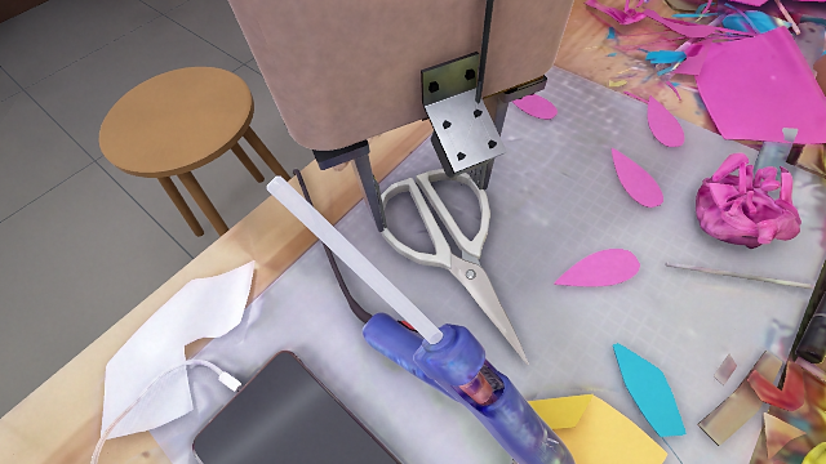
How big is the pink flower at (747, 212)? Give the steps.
Real size ≈ 6.9 cm
Opposite edges: (735, 153), (755, 247)
Apparent size = sqrt((755 - 735)^2 + (247 - 153)^2) = 96 px
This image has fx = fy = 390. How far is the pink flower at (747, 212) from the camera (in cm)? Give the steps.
Distance from the camera = focal length * real size / apparent size = 390 * 6.9 / 96 = 28.0 cm
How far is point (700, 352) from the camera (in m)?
0.251
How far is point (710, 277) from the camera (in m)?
0.276
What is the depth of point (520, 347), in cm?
25.1
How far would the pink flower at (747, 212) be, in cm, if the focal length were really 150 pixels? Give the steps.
Distance from the camera = focal length * real size / apparent size = 150 * 6.9 / 96 = 10.8 cm
